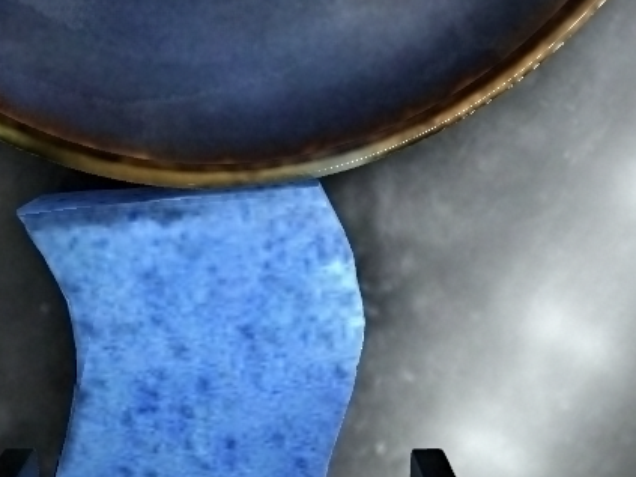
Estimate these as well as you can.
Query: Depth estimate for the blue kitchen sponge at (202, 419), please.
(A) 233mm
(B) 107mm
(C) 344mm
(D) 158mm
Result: D
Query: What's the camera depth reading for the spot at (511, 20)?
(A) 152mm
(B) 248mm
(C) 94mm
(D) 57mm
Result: A
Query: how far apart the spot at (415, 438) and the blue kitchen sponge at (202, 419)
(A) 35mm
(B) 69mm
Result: B
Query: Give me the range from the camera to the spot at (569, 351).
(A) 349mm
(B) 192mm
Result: B
